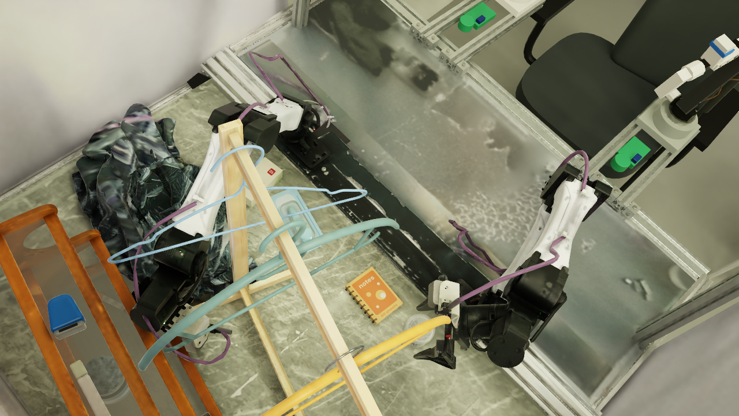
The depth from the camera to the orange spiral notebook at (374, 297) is 135 cm.
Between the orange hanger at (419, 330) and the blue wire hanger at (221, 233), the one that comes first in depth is the orange hanger.
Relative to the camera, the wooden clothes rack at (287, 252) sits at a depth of 73 cm.
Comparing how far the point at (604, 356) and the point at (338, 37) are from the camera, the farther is the point at (338, 37).
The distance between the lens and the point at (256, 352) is 127 cm.
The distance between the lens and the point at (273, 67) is 160 cm.
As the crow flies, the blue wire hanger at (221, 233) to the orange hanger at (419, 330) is 33 cm.
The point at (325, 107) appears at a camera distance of 156 cm.
